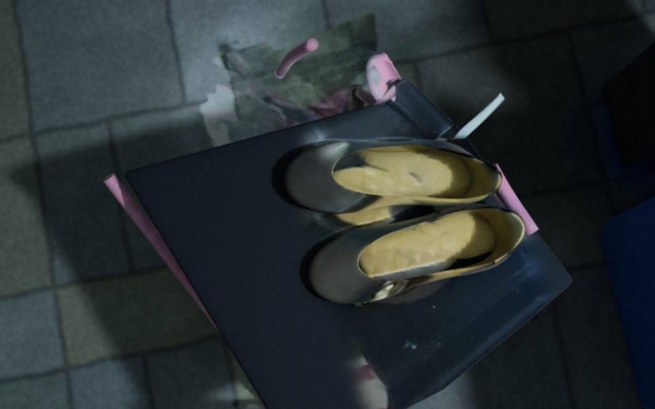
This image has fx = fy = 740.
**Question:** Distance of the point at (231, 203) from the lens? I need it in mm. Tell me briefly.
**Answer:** From where the picture was taken, the point at (231, 203) is about 910 mm away.

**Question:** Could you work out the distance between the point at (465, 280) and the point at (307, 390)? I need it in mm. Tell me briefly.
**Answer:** The real-world distance between the point at (465, 280) and the point at (307, 390) is approximately 226 mm.

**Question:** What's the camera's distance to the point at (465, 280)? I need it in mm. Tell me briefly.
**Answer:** Relative to the camera, the point at (465, 280) sits at a depth of 878 mm.

